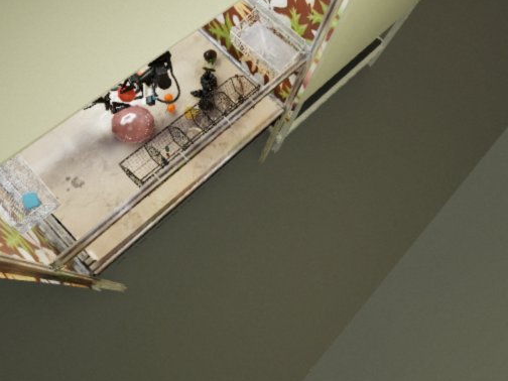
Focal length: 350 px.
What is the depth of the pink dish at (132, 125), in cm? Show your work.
Actual size ≈ 18.7 cm
Edge pixels: (114, 134), (152, 115)
Size in the image = √((152 - 114)² + (134 - 115)²) = 42 px
Depth = focal length · actual size / size in the image = 350 · 18.7 / 42 = 155.8 cm
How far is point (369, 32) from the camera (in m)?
1.80
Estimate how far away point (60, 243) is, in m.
1.46
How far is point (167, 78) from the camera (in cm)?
140.3
